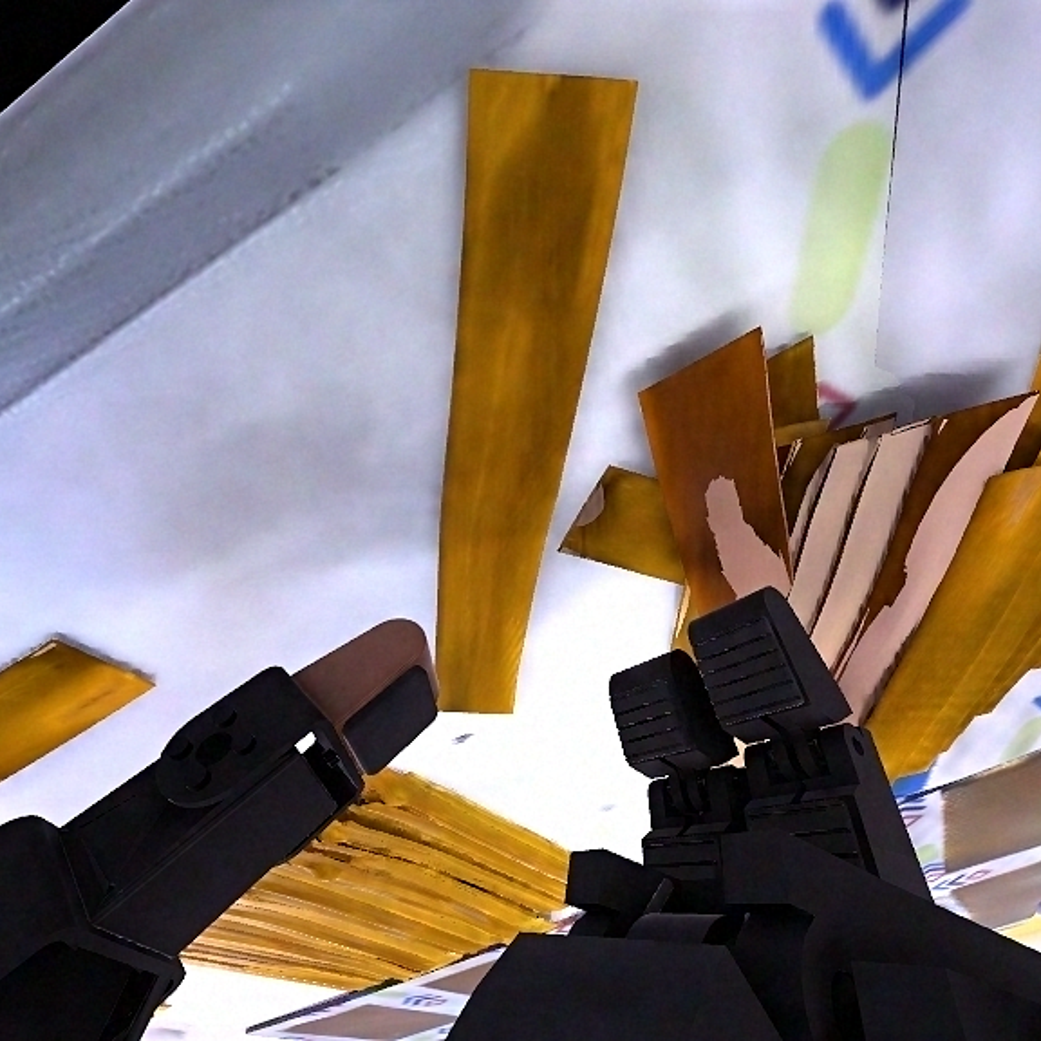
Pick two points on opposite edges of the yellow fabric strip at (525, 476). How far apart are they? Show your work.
True span ≈ 18.9 cm
Endpoints: (510, 713), (553, 74)
Span in pixels = √((553 - 510)² + (713 - 74)²) = 640 px
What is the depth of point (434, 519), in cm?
15.0
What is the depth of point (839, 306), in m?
0.128
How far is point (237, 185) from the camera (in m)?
0.099
